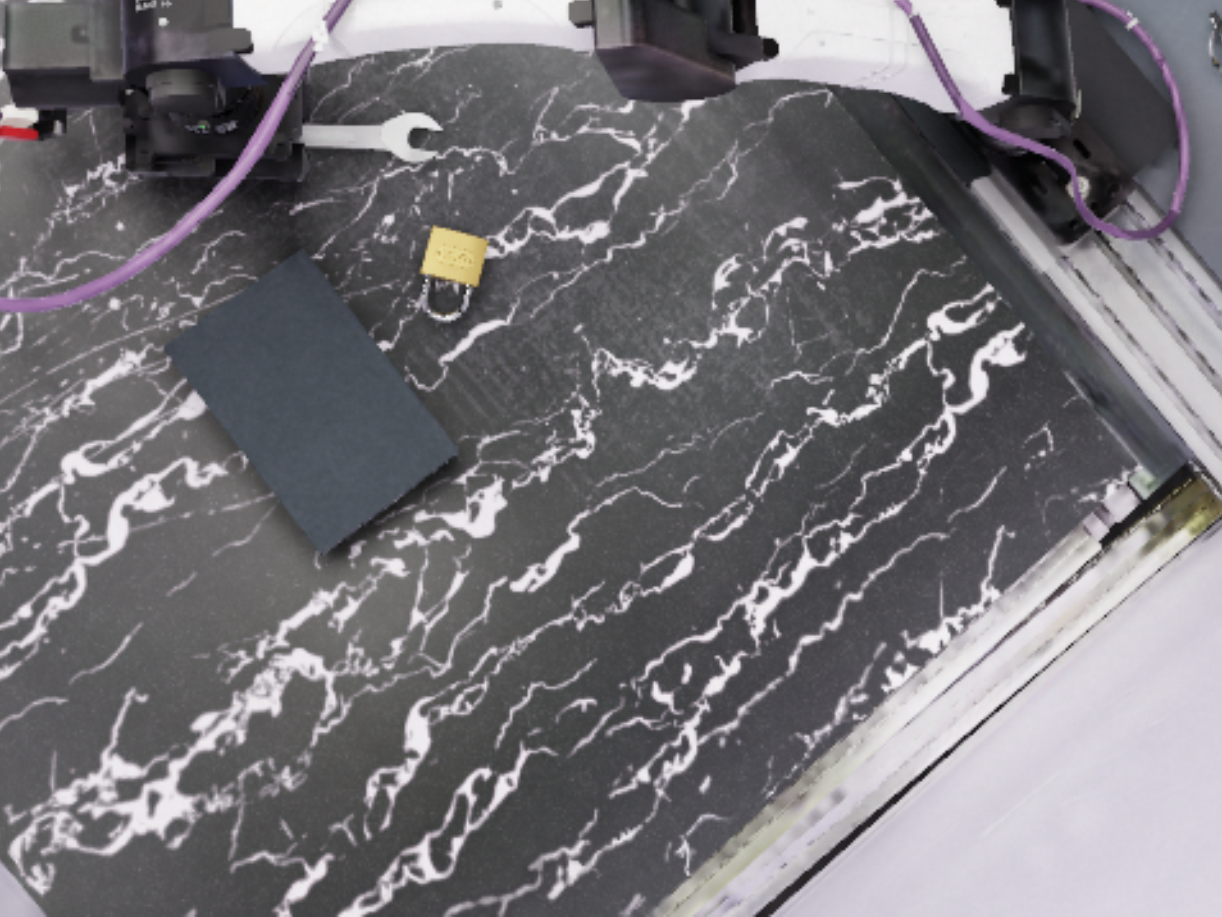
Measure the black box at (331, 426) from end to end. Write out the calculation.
Physical size ≈ 16.0 cm
Edges: (232, 297), (391, 504)
Apparent size = √((391 − 232)² + (504 − 297)²) = 261 px
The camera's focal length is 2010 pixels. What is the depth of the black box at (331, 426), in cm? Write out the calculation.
Distance from the camera = focal length × physical size / apparent size = 2010 × 16.0 / 261 = 123.2 cm
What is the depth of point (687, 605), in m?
1.277
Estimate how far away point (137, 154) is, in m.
1.166
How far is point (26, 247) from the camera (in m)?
1.243
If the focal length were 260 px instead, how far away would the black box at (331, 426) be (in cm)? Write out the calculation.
Distance from the camera = focal length × physical size / apparent size = 260 × 16.0 / 261 = 15.9 cm
